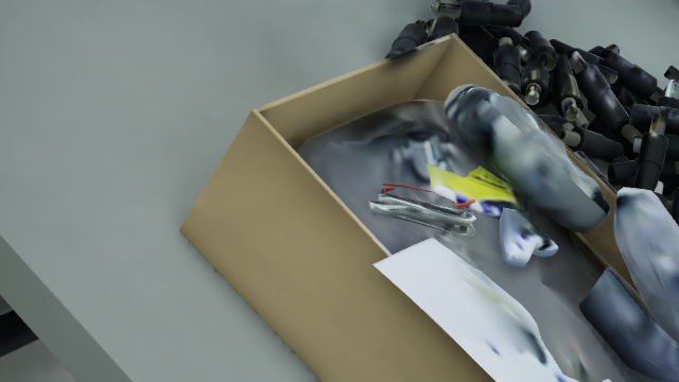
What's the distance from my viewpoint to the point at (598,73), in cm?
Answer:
114.7cm
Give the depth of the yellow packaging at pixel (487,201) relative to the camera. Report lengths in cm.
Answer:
92.5cm
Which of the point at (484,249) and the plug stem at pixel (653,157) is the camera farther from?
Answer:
The plug stem at pixel (653,157)
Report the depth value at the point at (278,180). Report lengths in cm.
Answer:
87.1cm
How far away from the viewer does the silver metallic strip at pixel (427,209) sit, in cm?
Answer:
88.6cm
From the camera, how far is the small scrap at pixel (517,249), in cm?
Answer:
89.6cm
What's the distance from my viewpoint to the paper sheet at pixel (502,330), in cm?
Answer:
84.7cm
